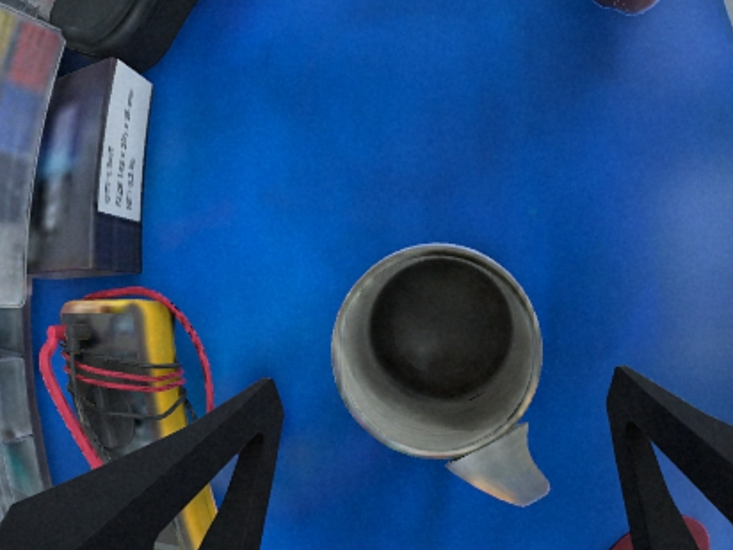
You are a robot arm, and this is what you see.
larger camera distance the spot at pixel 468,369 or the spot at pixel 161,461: the spot at pixel 468,369
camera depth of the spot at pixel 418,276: 243 mm
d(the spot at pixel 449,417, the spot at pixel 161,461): 147 mm
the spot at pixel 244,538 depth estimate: 92 mm
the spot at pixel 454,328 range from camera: 239 mm
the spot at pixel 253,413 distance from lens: 102 mm
